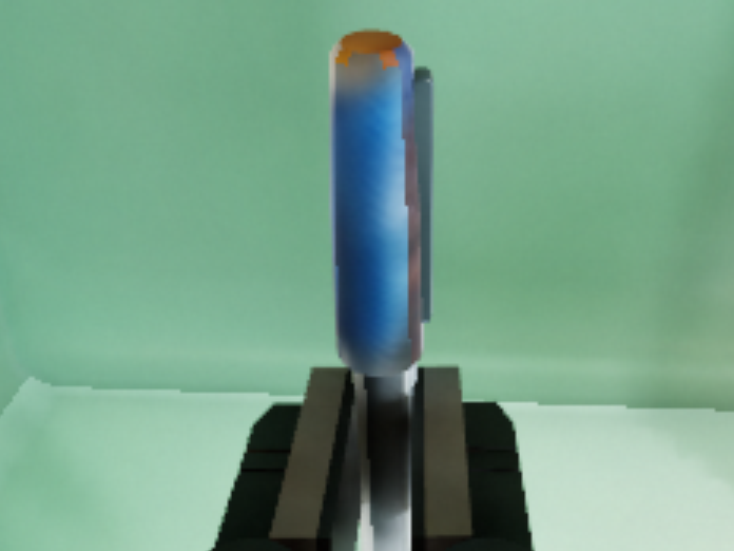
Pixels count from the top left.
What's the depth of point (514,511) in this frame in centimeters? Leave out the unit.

11.7

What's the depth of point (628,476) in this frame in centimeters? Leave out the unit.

26.8

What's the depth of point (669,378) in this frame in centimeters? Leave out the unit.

27.6

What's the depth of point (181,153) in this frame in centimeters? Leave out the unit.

24.5

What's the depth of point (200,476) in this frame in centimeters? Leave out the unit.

27.3

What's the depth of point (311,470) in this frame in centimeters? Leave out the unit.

11.9

